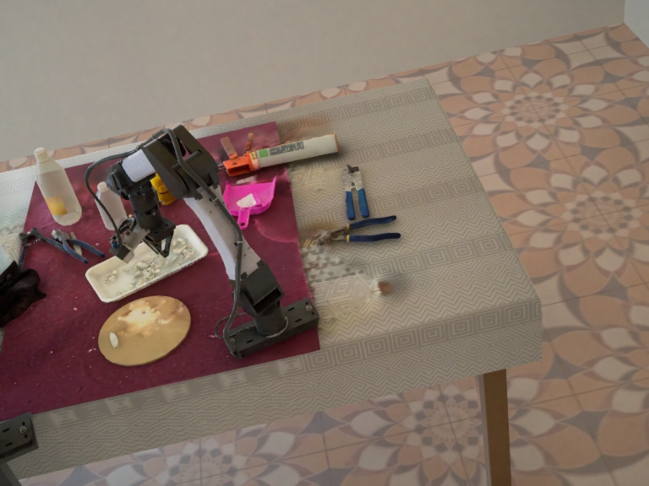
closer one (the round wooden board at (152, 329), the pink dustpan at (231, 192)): round wooden board
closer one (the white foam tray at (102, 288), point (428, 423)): white foam tray at (102, 288)
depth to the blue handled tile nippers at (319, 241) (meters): 2.05
